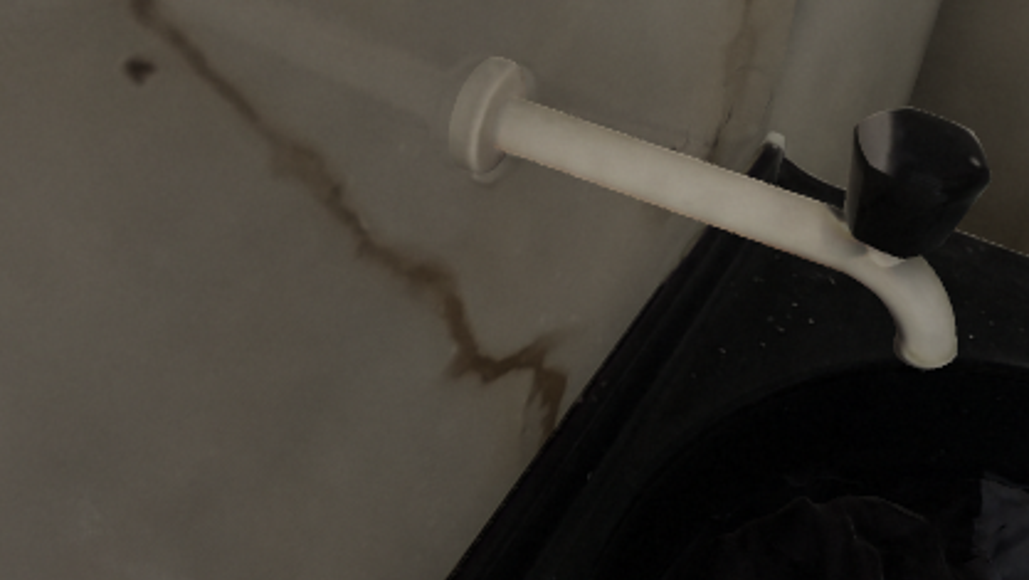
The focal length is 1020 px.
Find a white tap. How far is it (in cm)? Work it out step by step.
Pixel: (689, 181)
Endpoints: (456, 101), (954, 320)
Size in pixels = sqrt((954 - 456)^2 + (320 - 101)^2) = 544 px
Physical size: about 15.3 cm
Distance = focal length * physical size / size in pixels = 1020 * 15.3 / 544 = 28.7 cm
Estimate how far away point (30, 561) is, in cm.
20.6
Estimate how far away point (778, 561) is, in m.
0.533
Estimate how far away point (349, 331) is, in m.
0.286
